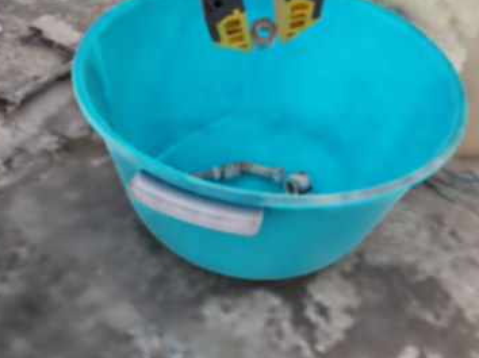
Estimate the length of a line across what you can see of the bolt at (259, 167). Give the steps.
Real span ≈ 4.1 cm
Edge pixels: (240, 160), (282, 176)
Span in pixels = √((282 - 240)² + (176 - 160)²) = 45 px
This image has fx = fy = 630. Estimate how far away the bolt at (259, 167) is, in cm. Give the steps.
Depth = focal length · real span / span in pixels = 630 · 4.1 / 45 = 57.4 cm
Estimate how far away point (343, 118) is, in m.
0.592
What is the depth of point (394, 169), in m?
0.519
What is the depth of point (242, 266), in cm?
44.6
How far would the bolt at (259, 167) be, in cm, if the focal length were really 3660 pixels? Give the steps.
Depth = focal length · real span / span in pixels = 3660 · 4.1 / 45 = 333.5 cm
